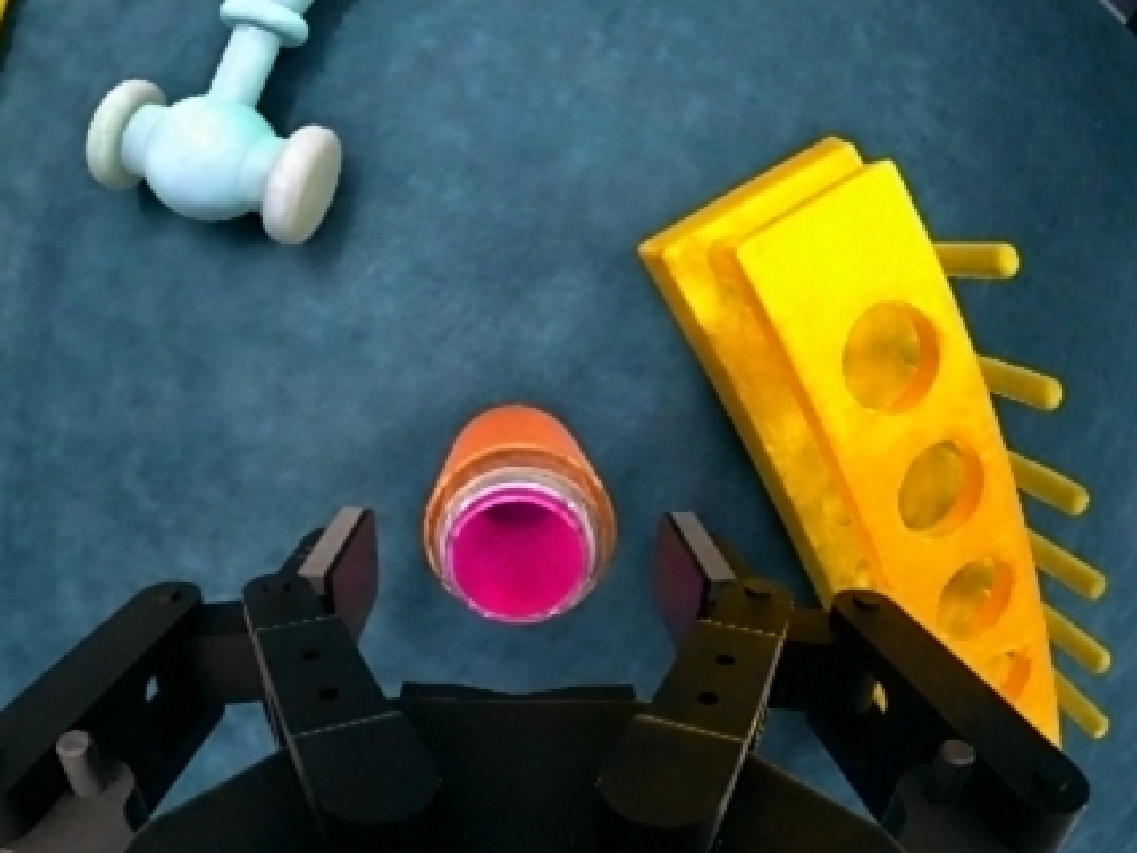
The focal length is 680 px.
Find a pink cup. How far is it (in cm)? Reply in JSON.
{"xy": [505, 540], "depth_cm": 19.3}
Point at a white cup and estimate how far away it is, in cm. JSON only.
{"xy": [500, 484], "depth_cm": 14.9}
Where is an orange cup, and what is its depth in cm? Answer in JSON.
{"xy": [518, 425], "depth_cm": 17.5}
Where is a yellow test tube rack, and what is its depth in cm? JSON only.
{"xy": [913, 454], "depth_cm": 11.9}
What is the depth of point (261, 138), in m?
0.17
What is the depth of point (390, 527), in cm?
21.8
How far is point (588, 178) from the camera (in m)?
0.19
